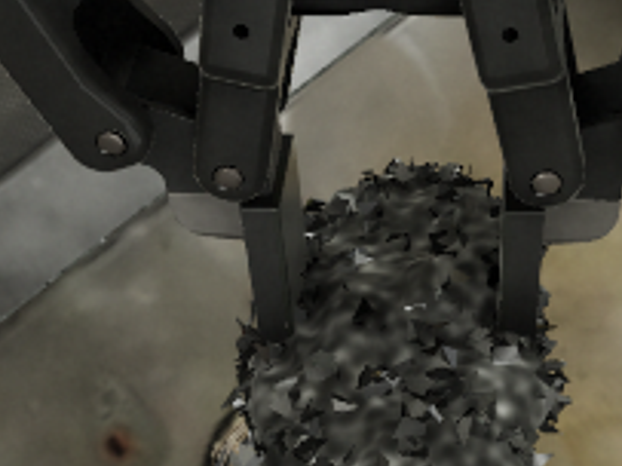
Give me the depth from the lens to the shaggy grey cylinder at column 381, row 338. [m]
0.212

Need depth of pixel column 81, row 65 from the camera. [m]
0.188

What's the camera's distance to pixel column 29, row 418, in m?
0.609

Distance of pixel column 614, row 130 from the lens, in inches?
7.4

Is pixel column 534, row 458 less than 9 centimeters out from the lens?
no

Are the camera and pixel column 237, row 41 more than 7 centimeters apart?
yes

